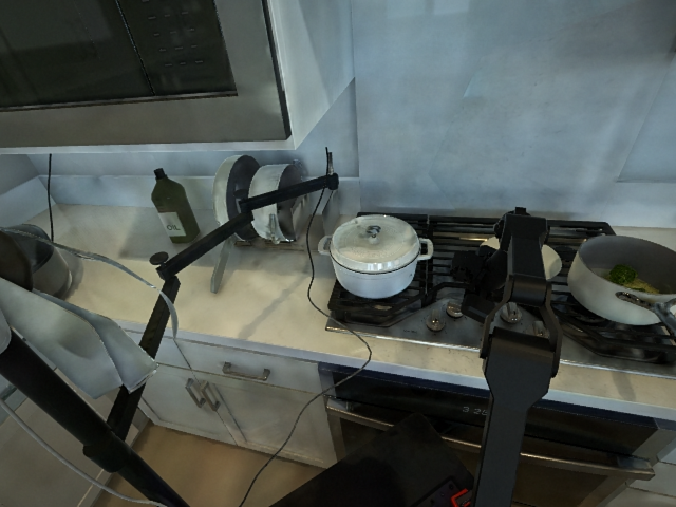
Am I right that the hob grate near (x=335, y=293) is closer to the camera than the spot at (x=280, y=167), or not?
yes
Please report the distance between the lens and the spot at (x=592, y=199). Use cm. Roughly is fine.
109 centimeters
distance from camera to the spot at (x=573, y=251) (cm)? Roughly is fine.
98 centimeters
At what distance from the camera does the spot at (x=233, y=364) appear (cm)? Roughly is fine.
100 centimeters
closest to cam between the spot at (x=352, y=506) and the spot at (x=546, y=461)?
the spot at (x=352, y=506)
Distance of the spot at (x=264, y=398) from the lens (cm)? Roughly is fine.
111 centimeters
